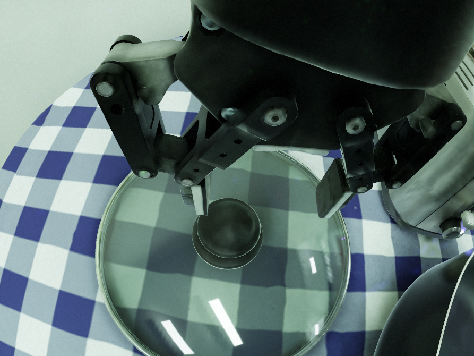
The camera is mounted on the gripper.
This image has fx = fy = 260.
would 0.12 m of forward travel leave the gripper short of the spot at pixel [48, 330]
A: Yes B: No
B: No
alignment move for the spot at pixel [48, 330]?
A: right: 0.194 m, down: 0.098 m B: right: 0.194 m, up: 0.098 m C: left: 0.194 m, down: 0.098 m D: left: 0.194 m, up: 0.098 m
C: left: 0.194 m, down: 0.098 m
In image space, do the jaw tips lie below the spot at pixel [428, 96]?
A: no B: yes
B: yes
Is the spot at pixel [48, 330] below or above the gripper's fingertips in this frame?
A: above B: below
B: below
